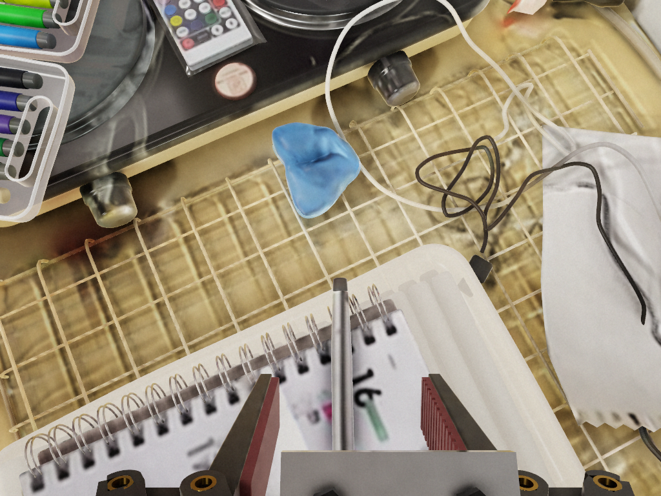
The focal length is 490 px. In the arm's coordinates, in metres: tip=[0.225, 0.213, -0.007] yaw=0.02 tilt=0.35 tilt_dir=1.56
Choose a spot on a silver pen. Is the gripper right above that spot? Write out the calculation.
Silver pen: at (341, 416)
Going straight down, the gripper lands at: (345, 392)
Error right in the picture ≈ -0.002 m
Error up in the picture ≈ -0.012 m
Picture right, in the arm's axes = (cos(yaw), sin(yaw)) = (cos(0.02), sin(0.02)) = (1.000, 0.020)
Picture up, in the arm's axes = (-sin(yaw), cos(yaw)) = (-0.020, 1.000)
Move = error right × picture right + error up × picture up = -0.002 × (1.000, 0.020) + (-0.012) × (-0.020, 1.000) = (-0.002, -0.012) m
Target = tip + move = (0.225, 0.213) + (-0.002, -0.012) = (0.223, 0.201) m
Length of the move = √((-0.002)² + (-0.012)²) = 0.012 m
Lined up (within 0.02 m)? 0.012 < 0.02, so yes
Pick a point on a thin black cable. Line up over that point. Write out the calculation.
Thin black cable: at (487, 151)
Going straight down, the gripper lands at: (345, 392)
Error right in the picture ≈ 0.105 m
Error up in the picture ≈ 0.160 m
Picture right, in the arm's axes = (cos(yaw), sin(yaw)) = (cos(0.02), sin(0.02)) = (1.000, 0.020)
Picture up, in the arm's axes = (-sin(yaw), cos(yaw)) = (-0.020, 1.000)
Move = error right × picture right + error up × picture up = 0.105 × (1.000, 0.020) + 0.160 × (-0.020, 1.000) = (0.102, 0.162) m
Target = tip + move = (0.225, 0.213) + (0.102, 0.162) = (0.327, 0.375) m
Length of the move = √(0.102² + 0.162²) = 0.191 m
Lined up to begin with (within 0.02 m)? 0.191 ≥ 0.02, so no
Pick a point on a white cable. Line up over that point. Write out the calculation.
White cable: at (568, 155)
Going straight down, the gripper lands at: (345, 392)
Error right in the picture ≈ 0.151 m
Error up in the picture ≈ 0.147 m
Picture right, in the arm's axes = (cos(yaw), sin(yaw)) = (cos(0.02), sin(0.02)) = (1.000, 0.020)
Picture up, in the arm's axes = (-sin(yaw), cos(yaw)) = (-0.020, 1.000)
Move = error right × picture right + error up × picture up = 0.151 × (1.000, 0.020) + 0.147 × (-0.020, 1.000) = (0.148, 0.150) m
Target = tip + move = (0.225, 0.213) + (0.148, 0.150) = (0.373, 0.363) m
Length of the move = √(0.148² + 0.150²) = 0.211 m
Lined up to begin with (within 0.02 m)? 0.211 ≥ 0.02, so no
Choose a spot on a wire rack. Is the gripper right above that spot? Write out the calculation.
Wire rack: at (4, 338)
Going straight down, the gripper lands at: (345, 392)
Error right in the picture ≈ -0.222 m
Error up in the picture ≈ 0.030 m
Picture right, in the arm's axes = (cos(yaw), sin(yaw)) = (cos(0.02), sin(0.02)) = (1.000, 0.020)
Picture up, in the arm's axes = (-sin(yaw), cos(yaw)) = (-0.020, 1.000)
Move = error right × picture right + error up × picture up = -0.222 × (1.000, 0.020) + 0.030 × (-0.020, 1.000) = (-0.223, 0.026) m
Target = tip + move = (0.225, 0.213) + (-0.223, 0.026) = (0.002, 0.239) m
Length of the move = √((-0.223)² + 0.026²) = 0.225 m
Lined up (within 0.02 m)? 0.225 ≥ 0.02, so no
